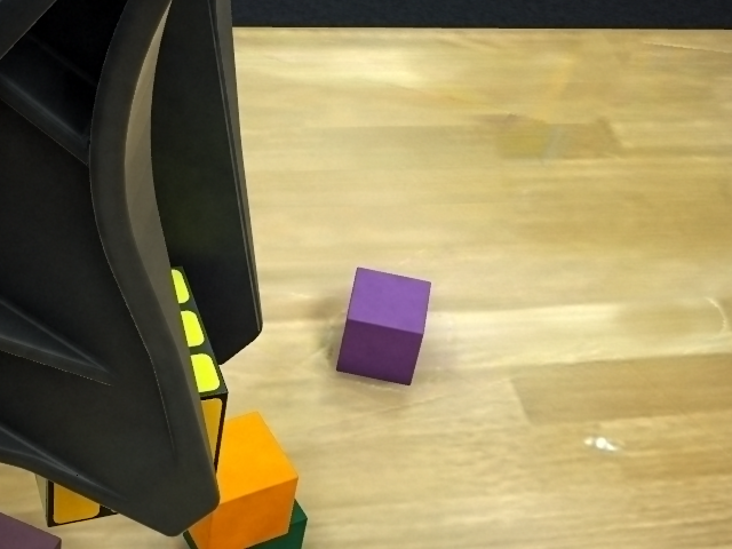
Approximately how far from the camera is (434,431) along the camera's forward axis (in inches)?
19.90

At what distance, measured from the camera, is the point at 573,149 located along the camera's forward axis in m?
0.628

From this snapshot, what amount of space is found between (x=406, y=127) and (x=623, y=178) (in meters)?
0.090

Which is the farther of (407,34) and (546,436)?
(407,34)

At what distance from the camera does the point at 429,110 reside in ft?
2.074

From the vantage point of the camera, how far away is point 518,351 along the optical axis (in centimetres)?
53.9

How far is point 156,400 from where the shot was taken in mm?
224

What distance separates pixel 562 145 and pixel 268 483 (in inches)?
10.38

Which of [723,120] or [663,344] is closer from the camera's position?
[663,344]

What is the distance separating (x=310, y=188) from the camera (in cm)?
58.5

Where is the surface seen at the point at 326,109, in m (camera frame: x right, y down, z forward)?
(-0.016, -0.066, 0.622)

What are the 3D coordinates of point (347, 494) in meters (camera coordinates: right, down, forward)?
(-0.006, 0.069, 0.481)

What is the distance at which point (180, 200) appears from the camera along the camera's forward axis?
0.257 meters

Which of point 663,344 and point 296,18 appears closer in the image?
point 663,344

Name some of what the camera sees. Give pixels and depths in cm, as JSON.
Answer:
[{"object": "small purple cube", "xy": [397, 340], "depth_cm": 50.4}]

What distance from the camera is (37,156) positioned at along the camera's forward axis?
0.642 feet

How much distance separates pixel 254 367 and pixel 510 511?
9.7 cm

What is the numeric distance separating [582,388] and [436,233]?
0.086 metres
